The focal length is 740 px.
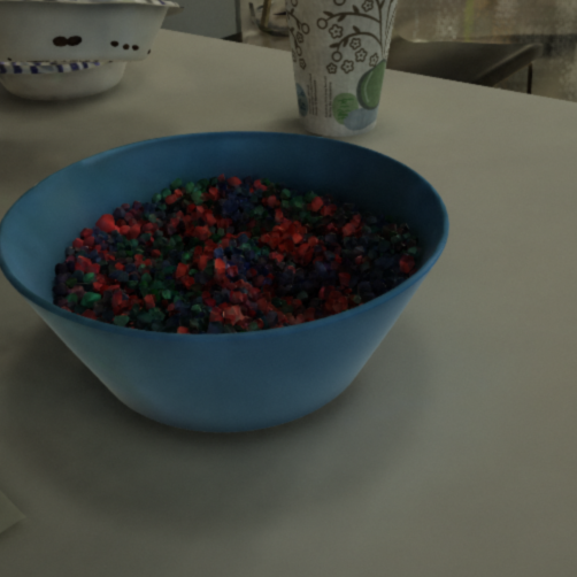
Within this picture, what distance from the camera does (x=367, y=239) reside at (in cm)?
31.2

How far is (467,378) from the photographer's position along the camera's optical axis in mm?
310

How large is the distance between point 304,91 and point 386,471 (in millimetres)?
340

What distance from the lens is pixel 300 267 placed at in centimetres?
32.5

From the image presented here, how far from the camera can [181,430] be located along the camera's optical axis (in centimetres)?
28.7

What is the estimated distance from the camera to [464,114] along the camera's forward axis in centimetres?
58.0

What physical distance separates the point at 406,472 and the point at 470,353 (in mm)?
78

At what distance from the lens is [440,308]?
354 mm

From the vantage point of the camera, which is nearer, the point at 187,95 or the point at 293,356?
the point at 293,356

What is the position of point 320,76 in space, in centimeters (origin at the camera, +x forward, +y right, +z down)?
(51.8, 2.2, -14.9)

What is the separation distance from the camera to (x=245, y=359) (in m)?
0.233

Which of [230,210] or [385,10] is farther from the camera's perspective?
[385,10]

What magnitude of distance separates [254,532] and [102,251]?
0.147 metres

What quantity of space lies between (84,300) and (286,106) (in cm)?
35.4

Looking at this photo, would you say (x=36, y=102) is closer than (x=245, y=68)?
Yes

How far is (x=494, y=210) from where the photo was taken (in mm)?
439

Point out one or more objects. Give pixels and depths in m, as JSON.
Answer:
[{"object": "blue bowl", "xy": [286, 374], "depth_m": 0.248}, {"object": "paper cup", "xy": [362, 7], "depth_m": 0.485}, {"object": "patterned bowl", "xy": [5, 35], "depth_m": 0.448}]

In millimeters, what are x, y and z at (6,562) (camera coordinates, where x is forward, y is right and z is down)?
(238, -89, 86)
